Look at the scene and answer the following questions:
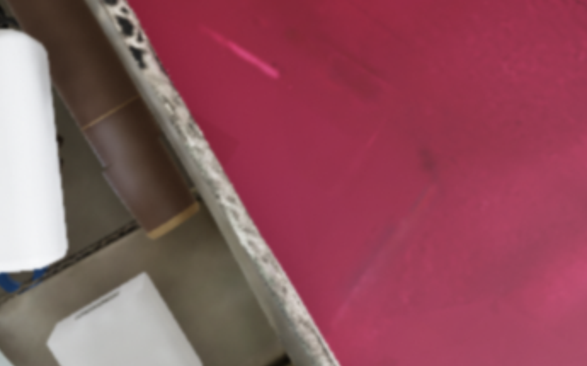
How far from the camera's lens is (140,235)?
8.36 inches

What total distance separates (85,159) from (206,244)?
0.04m

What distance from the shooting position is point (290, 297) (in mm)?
157

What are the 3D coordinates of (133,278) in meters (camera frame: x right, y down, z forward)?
(-0.040, 0.024, 0.213)

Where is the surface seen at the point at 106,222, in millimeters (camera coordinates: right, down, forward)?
(-47, 10, 214)

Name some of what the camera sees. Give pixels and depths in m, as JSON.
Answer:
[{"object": "small white charger cube", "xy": [114, 351], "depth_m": 0.195}]

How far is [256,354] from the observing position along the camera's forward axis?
0.22m

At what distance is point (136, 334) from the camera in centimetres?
19.5

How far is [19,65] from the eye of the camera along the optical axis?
173 mm

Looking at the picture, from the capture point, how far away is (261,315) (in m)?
0.22

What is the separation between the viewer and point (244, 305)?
21.7 cm

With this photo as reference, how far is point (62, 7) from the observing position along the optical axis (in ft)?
0.63
